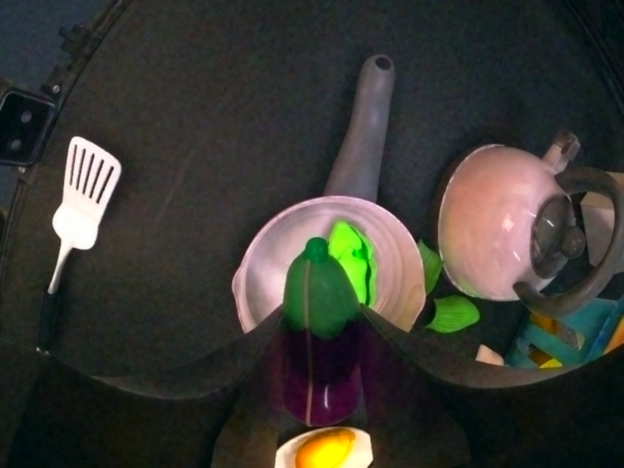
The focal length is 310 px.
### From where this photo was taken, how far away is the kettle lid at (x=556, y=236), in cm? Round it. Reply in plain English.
From the lens, the kettle lid at (x=556, y=236) is about 15 cm away.

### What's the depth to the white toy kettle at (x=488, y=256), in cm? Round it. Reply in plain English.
The white toy kettle at (x=488, y=256) appears at a camera distance of 17 cm.

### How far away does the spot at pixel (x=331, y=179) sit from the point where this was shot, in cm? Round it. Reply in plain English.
Relative to the camera, the spot at pixel (x=331, y=179) sits at a depth of 17 cm.

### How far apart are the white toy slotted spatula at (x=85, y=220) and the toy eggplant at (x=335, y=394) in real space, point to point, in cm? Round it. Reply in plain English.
The toy eggplant at (x=335, y=394) lies at a distance from the white toy slotted spatula at (x=85, y=220) of about 18 cm.

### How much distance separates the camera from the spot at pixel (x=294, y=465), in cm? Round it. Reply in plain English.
The spot at pixel (x=294, y=465) sits 23 cm from the camera.

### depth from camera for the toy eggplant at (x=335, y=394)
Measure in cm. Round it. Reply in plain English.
Along the camera's viewing axis, the toy eggplant at (x=335, y=394) is 11 cm out.

